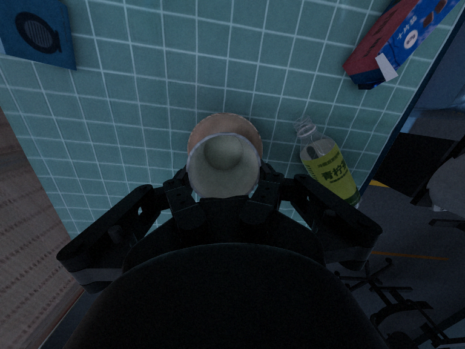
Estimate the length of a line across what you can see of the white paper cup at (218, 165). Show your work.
Actual size ≈ 6.7 cm
Opposite edges: (186, 165), (260, 165)
Size in pixels = 260 - 186 = 74 px
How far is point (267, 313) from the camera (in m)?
0.020
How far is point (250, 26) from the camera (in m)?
0.204
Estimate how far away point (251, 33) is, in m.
0.207
